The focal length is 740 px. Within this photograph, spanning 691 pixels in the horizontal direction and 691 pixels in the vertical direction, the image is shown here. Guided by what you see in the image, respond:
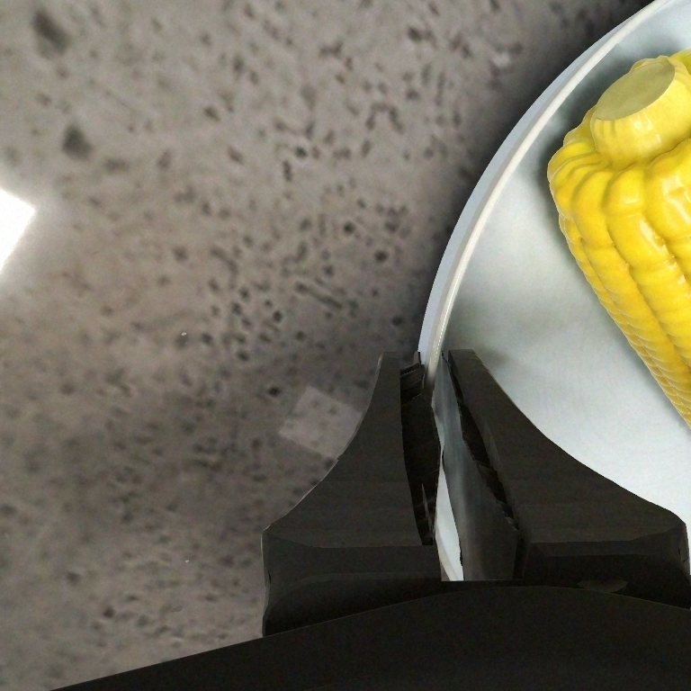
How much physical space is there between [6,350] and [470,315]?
0.288 feet

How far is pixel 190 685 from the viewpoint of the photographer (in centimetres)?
6.5

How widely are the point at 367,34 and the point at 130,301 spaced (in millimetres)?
64

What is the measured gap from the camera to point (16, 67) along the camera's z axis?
0.11m

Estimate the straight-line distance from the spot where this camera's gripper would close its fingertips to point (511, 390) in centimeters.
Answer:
2.8

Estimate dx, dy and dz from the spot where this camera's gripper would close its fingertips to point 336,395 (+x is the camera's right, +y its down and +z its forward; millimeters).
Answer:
(-17, 2, 10)

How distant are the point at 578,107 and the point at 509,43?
18 millimetres

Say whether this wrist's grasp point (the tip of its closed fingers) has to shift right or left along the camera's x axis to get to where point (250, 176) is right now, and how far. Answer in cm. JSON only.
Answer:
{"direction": "left", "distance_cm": 3.2}

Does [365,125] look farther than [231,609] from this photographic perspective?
No

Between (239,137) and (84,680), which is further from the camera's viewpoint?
(84,680)

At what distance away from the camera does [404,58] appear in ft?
0.45

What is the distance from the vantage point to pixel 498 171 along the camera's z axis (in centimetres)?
12.7

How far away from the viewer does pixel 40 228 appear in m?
0.12

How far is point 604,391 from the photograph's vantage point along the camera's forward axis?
0.18 metres

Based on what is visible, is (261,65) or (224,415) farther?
(224,415)

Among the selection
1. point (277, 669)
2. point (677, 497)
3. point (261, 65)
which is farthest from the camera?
point (677, 497)

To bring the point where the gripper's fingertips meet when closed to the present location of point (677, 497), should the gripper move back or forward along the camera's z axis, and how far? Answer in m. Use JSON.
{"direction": "forward", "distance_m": 0.057}

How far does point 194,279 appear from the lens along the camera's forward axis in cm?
13.6

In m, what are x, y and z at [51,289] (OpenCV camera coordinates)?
(-0.050, -0.010, 0.127)

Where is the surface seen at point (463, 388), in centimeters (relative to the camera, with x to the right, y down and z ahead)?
(2.0, 0.7, 12.5)

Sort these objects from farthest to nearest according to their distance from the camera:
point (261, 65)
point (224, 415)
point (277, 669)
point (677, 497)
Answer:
point (677, 497)
point (224, 415)
point (261, 65)
point (277, 669)

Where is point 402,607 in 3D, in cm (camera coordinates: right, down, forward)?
(0.5, 2.2, 6.3)

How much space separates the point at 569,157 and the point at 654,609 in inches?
3.54

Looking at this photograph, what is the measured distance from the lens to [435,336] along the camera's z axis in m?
0.13

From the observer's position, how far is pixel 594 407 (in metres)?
0.18

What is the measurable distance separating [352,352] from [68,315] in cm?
5.6

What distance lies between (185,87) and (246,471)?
77 millimetres
